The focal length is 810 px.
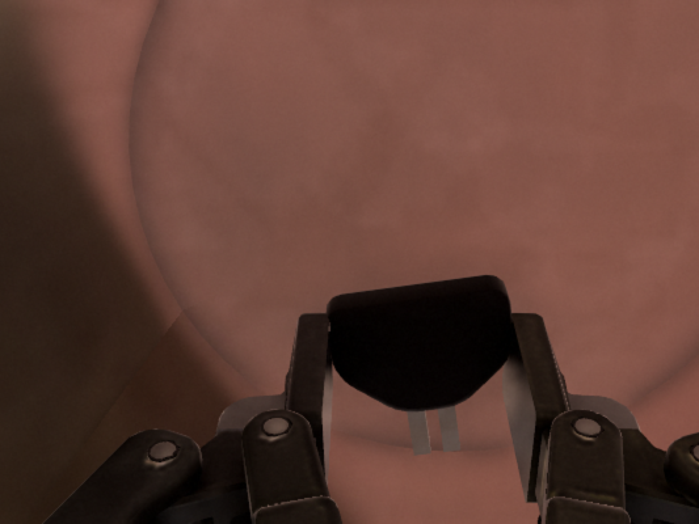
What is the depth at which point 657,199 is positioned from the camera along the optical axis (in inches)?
7.79

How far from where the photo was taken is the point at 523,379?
156 mm

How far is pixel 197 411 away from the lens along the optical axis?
0.682 feet

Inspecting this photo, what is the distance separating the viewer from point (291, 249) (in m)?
0.211

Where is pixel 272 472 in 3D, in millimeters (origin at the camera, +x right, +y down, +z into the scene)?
(-12, 33, 126)

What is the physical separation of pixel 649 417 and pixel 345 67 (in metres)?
0.122

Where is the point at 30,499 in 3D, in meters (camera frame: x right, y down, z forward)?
(-0.061, 0.046, 0.157)

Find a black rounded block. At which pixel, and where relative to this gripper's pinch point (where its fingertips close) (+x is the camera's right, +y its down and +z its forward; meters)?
[395, 334], offset (-0.006, -0.003, -0.009)

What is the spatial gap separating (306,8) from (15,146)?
2.84 inches

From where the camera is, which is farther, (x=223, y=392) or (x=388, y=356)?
(x=223, y=392)

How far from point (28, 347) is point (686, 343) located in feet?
0.533

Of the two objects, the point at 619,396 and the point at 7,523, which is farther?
the point at 619,396

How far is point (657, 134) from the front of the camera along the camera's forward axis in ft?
0.628

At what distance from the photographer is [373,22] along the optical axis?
18.6cm

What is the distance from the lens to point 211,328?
0.731ft

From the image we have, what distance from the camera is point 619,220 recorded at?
0.201 m

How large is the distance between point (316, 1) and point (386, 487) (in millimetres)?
127
